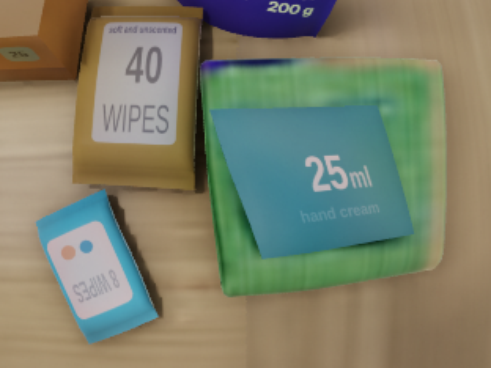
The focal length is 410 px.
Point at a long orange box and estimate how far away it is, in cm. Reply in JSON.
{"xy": [10, 18], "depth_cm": 21.0}
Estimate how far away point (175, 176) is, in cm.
26.3
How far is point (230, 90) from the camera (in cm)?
25.8
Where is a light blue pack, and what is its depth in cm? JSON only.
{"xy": [125, 304], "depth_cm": 25.1}
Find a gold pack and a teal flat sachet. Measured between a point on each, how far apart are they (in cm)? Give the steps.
Gold pack: pixel (139, 110), depth ≈ 25.2 cm
Teal flat sachet: pixel (309, 151), depth ≈ 24.9 cm
Gap in the image plane ≈ 10.9 cm
Depth gap = 25.2 - 24.9 = 0.3 cm
Total distance = √(gap in the image plane² + depth gap²) = √(10.9² + 0.3²) = 10.9 cm
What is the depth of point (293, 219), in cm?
24.4
